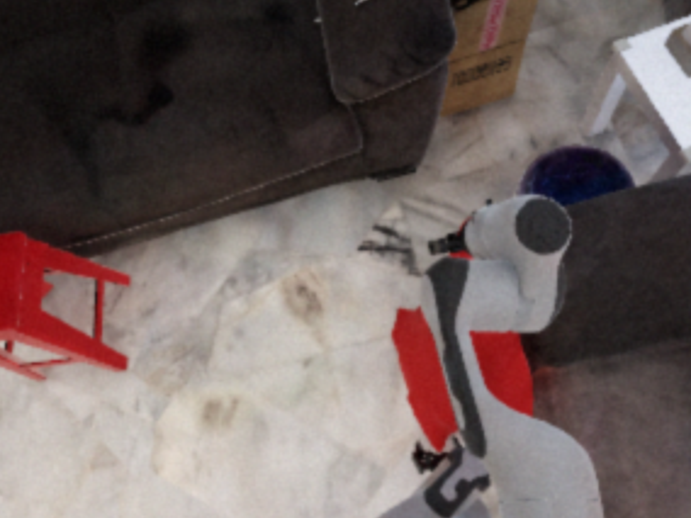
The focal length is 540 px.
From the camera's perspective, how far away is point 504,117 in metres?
1.739

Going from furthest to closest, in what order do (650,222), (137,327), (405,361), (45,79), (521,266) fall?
(137,327) → (45,79) → (405,361) → (650,222) → (521,266)

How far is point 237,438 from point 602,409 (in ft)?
3.146

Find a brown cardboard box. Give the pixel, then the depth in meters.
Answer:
(480, 81), 1.645 meters

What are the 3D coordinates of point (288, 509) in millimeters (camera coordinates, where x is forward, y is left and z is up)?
(1422, 156, -678)

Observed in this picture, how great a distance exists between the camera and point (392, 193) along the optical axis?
170.4 centimetres

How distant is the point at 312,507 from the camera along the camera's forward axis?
141.6 centimetres

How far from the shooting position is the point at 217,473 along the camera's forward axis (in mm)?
1479

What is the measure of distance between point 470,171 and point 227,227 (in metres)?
0.780

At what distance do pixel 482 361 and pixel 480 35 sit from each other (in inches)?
35.43

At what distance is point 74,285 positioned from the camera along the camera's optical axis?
1749mm

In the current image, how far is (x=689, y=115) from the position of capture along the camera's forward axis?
1287 mm

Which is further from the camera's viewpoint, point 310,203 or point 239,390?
point 310,203

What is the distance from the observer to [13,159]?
1392 millimetres

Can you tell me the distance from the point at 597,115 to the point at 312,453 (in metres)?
1.230

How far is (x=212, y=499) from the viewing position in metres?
1.456

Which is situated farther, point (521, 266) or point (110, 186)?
point (110, 186)

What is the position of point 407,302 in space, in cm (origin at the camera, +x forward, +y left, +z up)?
(157.6, -17.7, -12.8)
